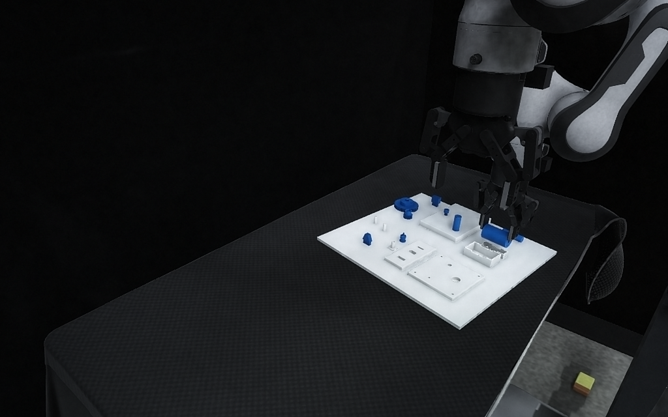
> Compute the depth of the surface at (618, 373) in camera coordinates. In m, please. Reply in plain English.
From where the picture was taken, the surface at (618, 373) is about 1.765 m away.
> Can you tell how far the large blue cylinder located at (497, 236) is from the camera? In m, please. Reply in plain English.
Relative to the camera, the large blue cylinder located at (497, 236) sits at a depth of 0.970 m.
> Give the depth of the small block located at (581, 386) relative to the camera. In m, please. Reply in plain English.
From the lens, the small block located at (581, 386) is about 1.672 m away.
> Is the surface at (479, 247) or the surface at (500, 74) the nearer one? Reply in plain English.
For the surface at (479, 247) versus the surface at (500, 74), closer to the camera is the surface at (500, 74).
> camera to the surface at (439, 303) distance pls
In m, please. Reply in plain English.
By my estimate, the surface at (439, 303) is 0.842 m from the camera.
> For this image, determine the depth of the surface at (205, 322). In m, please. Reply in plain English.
The estimated depth of the surface at (205, 322) from the camera is 0.782 m.
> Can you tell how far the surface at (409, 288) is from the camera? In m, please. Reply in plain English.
From the viewpoint of this photo, the surface at (409, 288) is 0.878 m away.
